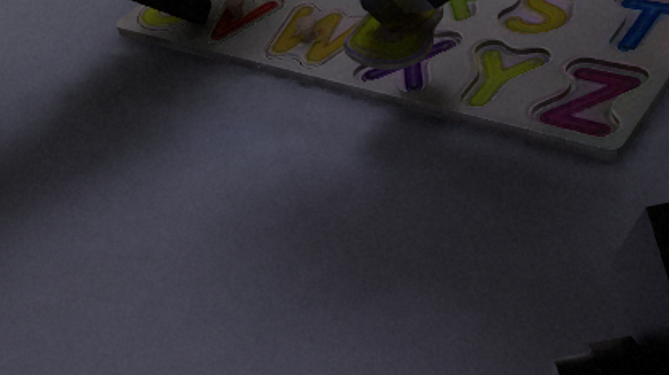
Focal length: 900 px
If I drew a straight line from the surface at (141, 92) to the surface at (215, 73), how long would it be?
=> 4.1 centimeters
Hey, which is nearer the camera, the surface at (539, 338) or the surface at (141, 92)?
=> the surface at (539, 338)
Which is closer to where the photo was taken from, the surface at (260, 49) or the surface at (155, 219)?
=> the surface at (155, 219)
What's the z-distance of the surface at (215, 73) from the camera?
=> 46.5 centimeters
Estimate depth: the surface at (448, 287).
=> 32.8 centimeters
